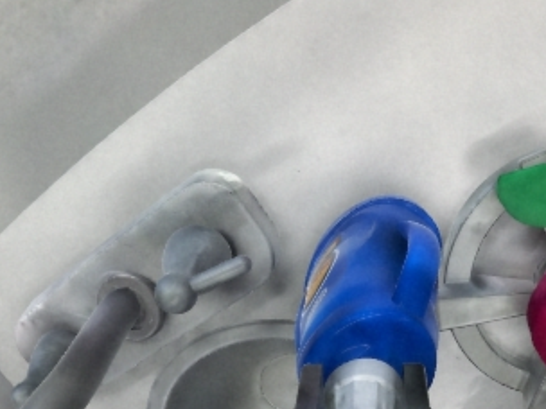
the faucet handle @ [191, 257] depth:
232 mm
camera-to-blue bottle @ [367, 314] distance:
172 mm
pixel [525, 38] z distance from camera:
228 mm
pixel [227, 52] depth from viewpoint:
251 mm
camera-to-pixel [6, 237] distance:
295 mm
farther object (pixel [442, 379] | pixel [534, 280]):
pixel [442, 379]
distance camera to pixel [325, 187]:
261 mm
